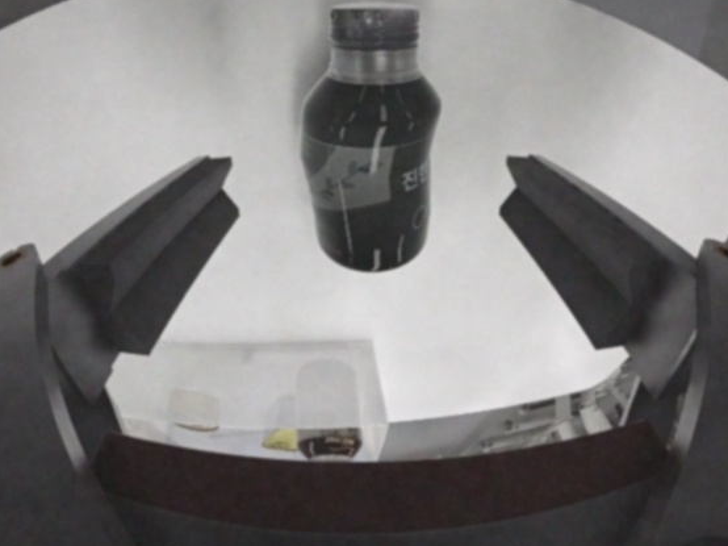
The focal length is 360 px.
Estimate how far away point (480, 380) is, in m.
0.47
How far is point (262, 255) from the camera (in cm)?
26.2
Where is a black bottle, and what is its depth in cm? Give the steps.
Location: (389, 182)
Edges: (299, 157), (431, 157)
Size in the image = 431 - 299 = 132 px
True size ≈ 6.0 cm
Distance = focal length * true size / size in the image = 360 * 6.0 / 132 = 16.4 cm
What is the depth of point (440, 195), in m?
0.24
